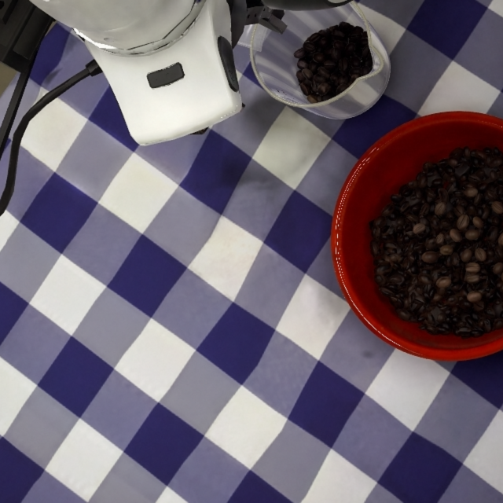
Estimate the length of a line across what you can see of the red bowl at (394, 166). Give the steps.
True span ≈ 16.3 cm
Edge pixels: (446, 111), (446, 360)
Span in pixels = 360 - 111 = 249 px
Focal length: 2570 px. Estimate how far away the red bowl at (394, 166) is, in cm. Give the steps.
Depth = focal length · true span / span in pixels = 2570 · 16.3 / 249 = 168.2 cm
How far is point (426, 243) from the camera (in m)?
1.706
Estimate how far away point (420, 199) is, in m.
1.715
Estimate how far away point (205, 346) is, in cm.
177.2
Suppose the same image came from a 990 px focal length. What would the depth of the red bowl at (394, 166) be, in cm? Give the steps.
Depth = focal length · true span / span in pixels = 990 · 16.3 / 249 = 64.8 cm
